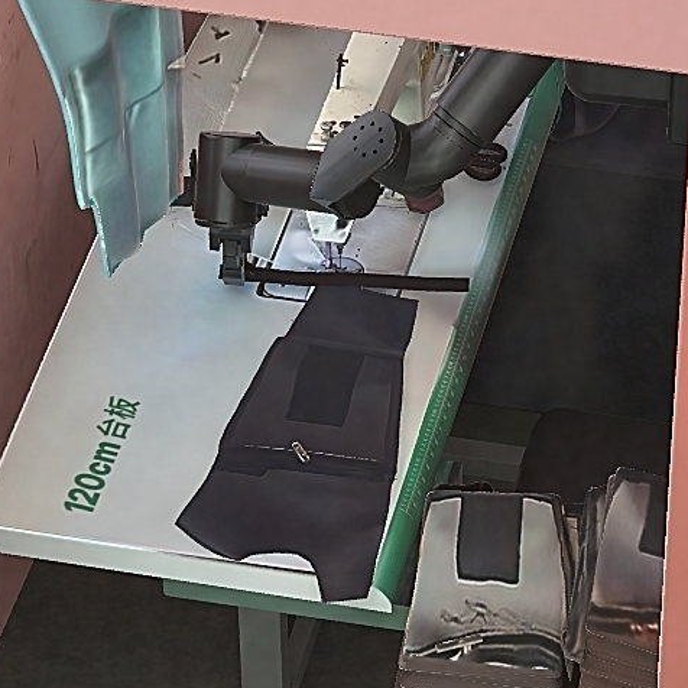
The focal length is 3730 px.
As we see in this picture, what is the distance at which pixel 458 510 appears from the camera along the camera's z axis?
14.685 feet

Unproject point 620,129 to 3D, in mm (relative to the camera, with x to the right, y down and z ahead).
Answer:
(413, -320, 5581)

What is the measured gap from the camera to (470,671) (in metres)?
4.37

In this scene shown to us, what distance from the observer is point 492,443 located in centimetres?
574.8

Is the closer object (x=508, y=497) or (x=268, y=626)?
(x=508, y=497)

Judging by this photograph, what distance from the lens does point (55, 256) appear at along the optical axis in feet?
18.06

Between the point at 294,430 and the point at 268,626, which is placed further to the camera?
the point at 268,626

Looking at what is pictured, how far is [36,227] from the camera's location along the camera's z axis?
538.5 cm

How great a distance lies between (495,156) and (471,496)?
771mm

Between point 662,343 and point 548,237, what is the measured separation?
0.25m

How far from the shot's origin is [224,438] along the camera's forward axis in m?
4.68

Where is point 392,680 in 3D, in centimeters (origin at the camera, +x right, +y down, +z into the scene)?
(7.0, 48.8, 540.7)

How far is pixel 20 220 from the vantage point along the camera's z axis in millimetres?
5300

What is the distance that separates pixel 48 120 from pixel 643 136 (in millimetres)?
893

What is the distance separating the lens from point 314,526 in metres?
4.55

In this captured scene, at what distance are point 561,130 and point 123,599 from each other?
0.95 metres
